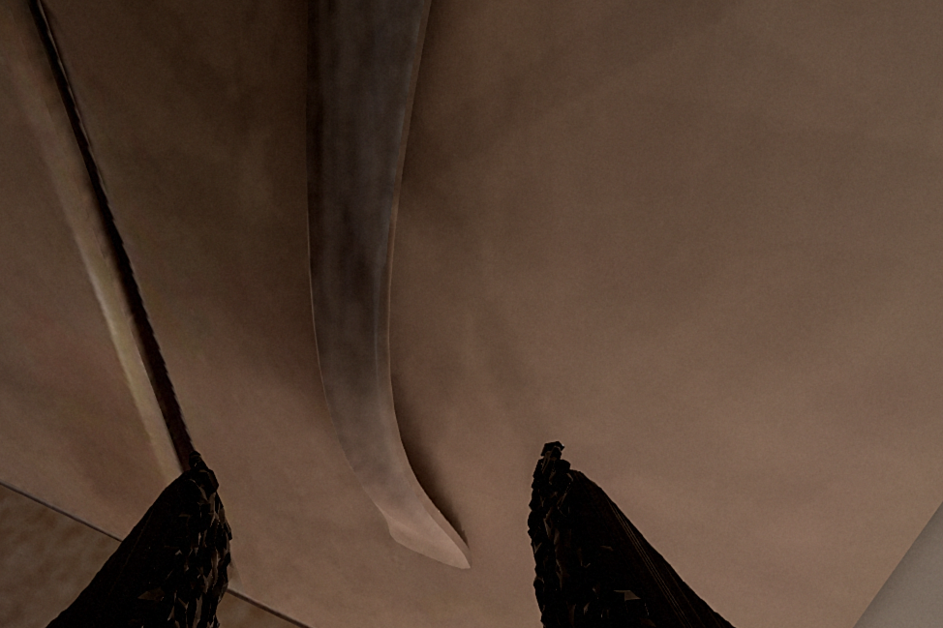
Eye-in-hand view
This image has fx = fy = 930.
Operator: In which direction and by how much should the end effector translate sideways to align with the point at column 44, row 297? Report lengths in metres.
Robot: Close to 0.081m left.
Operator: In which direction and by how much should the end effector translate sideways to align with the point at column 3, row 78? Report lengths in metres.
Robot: Close to 0.070m left.
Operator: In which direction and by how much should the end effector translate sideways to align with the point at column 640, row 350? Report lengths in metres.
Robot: Close to 0.041m right.
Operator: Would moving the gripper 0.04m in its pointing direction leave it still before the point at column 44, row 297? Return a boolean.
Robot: true
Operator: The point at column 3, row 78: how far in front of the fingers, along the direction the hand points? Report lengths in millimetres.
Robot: Around 87mm to go.
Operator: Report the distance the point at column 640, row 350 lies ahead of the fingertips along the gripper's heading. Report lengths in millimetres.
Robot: The point at column 640, row 350: 29mm.
